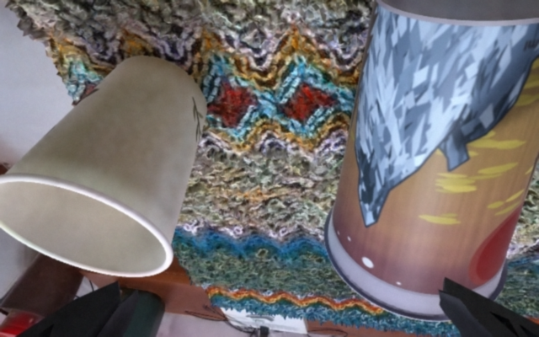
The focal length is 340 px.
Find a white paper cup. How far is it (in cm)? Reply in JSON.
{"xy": [133, 196], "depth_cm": 11.9}
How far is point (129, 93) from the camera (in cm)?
14.5
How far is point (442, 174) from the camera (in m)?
0.108
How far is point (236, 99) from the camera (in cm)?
17.9
